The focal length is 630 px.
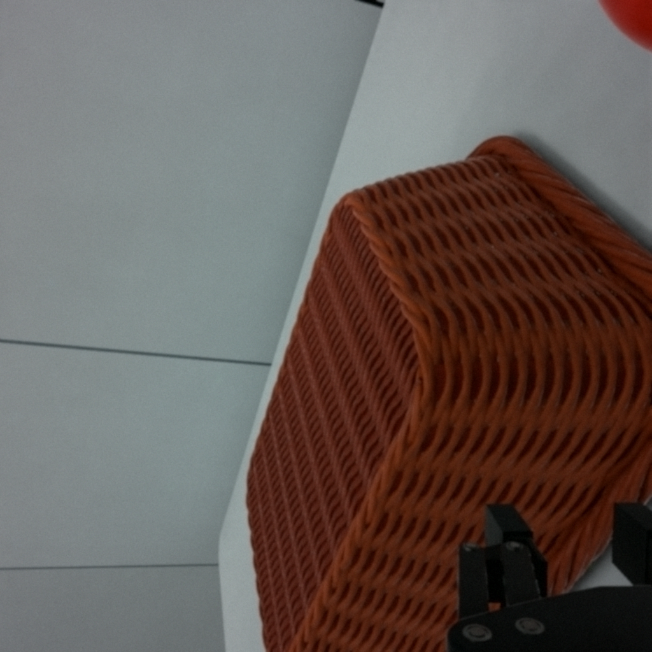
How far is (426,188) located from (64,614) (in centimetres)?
96.6

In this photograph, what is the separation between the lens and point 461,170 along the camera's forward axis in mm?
309

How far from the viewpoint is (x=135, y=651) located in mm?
1086

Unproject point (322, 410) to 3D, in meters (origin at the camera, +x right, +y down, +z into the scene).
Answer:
(-0.002, 0.041, 0.308)

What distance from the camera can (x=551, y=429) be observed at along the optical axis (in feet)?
0.715

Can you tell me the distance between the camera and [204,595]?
3.371 ft

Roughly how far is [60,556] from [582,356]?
2.896 feet

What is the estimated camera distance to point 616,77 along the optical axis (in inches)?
10.69

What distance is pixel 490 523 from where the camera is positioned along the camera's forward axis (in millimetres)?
176

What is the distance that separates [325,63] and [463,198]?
335mm

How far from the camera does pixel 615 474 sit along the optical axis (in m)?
0.228

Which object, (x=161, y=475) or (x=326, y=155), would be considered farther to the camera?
(x=161, y=475)

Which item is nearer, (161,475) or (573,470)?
(573,470)

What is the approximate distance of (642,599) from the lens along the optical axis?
0.124 metres

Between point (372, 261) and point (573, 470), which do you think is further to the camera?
point (372, 261)

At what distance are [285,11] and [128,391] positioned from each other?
44.7 cm

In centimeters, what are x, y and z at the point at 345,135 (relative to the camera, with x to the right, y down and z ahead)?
(1.8, -17.9, 59.7)
